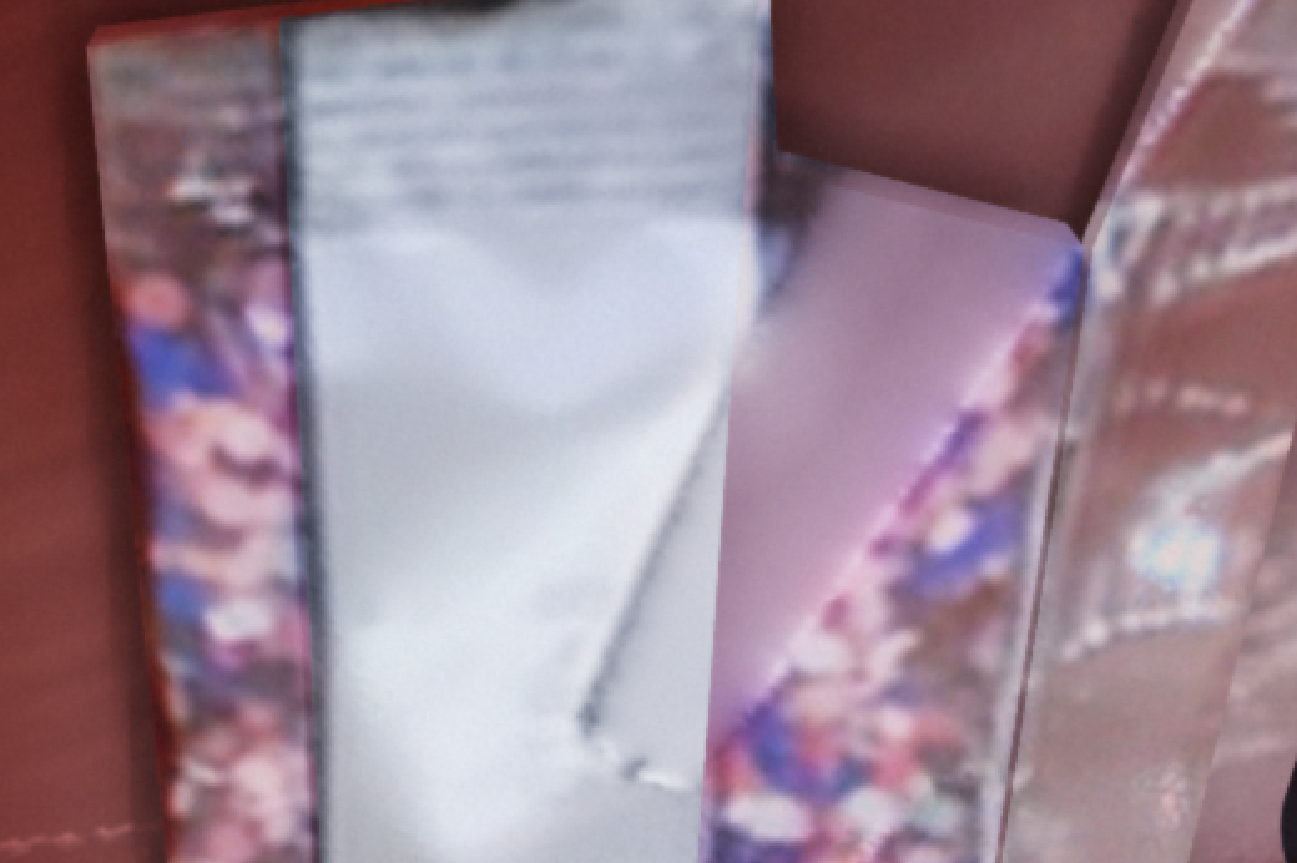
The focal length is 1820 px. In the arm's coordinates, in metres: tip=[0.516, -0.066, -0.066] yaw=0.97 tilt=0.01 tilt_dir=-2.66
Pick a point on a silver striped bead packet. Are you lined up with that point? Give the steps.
Silver striped bead packet: at (747, 669)
Spot straight below the gripper: (589, 576)
Offset right in the picture ≈ 0.009 m
Offset up in the picture ≈ -0.007 m
Picture right, in the arm's axes = (cos(yaw), sin(yaw)) = (cos(0.97), sin(0.97)) = (0.565, 0.825)
Picture up, in the arm's axes = (-sin(yaw), cos(yaw)) = (-0.825, 0.565)
Move = offset right · picture right + offset up · picture up = 0.009 · (0.565, 0.825) + (-0.007) · (-0.825, 0.565) = (0.011, 0.003) m
Target = tip + move = (0.516, -0.066) + (0.011, 0.003) = (0.527, -0.063) m
Length of the move = √(0.011² + 0.003²) = 0.011 m
Lined up (within 0.02 m)? 0.011 < 0.02, so yes
